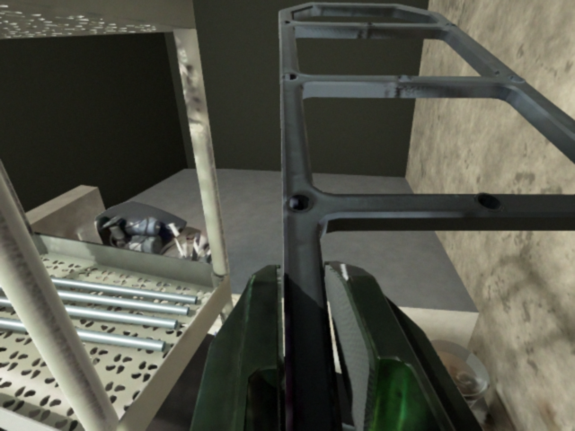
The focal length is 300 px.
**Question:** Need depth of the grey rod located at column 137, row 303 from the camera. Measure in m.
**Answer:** about 0.307 m

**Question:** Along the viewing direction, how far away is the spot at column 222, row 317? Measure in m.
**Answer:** about 0.347 m

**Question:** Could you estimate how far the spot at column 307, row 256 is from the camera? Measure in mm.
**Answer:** about 107 mm

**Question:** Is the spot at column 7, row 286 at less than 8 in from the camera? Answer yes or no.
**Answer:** yes

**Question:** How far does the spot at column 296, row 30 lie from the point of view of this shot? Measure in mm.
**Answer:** about 288 mm

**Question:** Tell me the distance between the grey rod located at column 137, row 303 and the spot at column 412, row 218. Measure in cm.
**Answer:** about 28.9 cm

